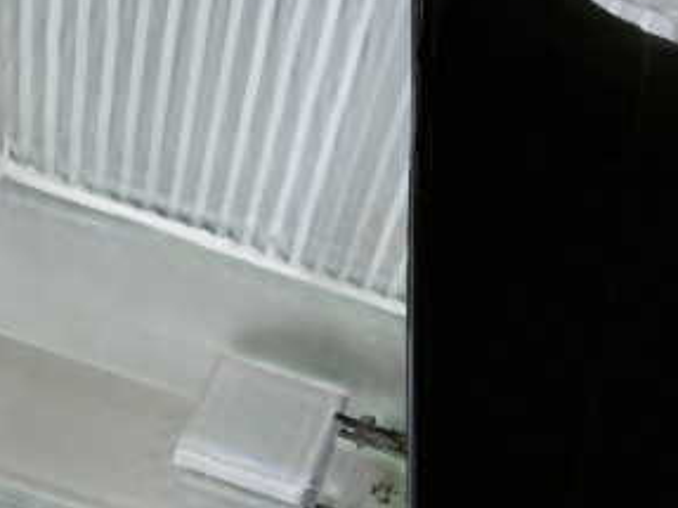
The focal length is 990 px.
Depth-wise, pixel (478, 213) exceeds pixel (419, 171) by one inch.
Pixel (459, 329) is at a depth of seven inches.
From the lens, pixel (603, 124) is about seven inches away.
